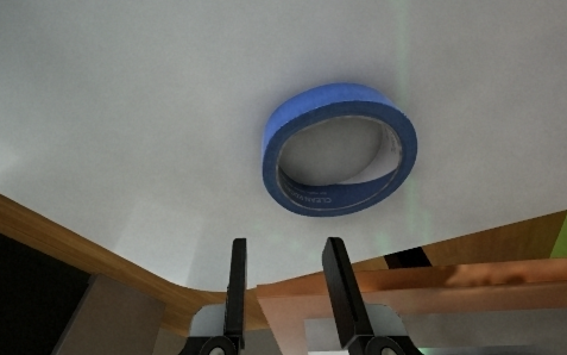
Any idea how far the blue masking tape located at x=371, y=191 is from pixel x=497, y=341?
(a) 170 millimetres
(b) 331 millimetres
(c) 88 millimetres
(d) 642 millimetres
(b) 331 millimetres
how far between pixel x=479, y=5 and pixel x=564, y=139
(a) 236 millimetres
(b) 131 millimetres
(b) 131 millimetres
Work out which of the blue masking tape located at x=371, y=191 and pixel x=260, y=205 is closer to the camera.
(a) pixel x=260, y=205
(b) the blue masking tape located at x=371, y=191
(b) the blue masking tape located at x=371, y=191
